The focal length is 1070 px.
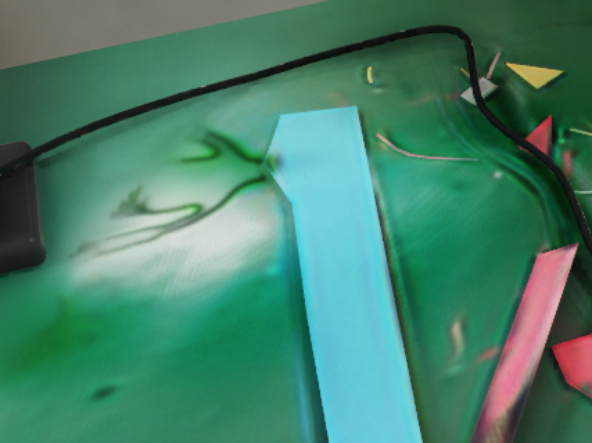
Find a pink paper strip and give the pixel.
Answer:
[530,349]

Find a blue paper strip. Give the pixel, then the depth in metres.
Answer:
(318, 172), 0.471 metres

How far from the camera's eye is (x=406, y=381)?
15.97 inches

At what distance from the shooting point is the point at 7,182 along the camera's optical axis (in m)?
0.461

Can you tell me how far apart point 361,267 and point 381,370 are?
48 mm

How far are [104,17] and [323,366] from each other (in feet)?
4.244

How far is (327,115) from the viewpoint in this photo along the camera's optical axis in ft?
1.608

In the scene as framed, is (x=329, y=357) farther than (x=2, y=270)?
No

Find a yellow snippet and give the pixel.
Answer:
(537, 76)

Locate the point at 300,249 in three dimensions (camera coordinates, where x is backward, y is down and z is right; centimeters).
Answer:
(-44.7, 1.2, 0.2)

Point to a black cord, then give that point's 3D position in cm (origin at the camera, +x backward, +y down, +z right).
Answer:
[519, 139], at (-46.3, -3.6, 9.7)

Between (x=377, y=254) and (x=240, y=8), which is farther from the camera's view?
(x=240, y=8)

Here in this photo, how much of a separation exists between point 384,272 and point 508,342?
0.057 metres

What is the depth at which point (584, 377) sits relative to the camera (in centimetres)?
40.4

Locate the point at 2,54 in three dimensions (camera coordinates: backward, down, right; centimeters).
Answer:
(-159.0, -24.7, -43.5)

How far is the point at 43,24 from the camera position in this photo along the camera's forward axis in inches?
63.79

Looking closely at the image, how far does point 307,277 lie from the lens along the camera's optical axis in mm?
438

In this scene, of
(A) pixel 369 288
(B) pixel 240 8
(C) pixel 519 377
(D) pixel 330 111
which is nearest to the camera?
(C) pixel 519 377

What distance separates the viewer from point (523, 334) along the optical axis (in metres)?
0.414

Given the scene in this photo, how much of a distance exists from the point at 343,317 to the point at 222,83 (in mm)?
138

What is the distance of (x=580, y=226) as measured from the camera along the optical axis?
1.427 ft
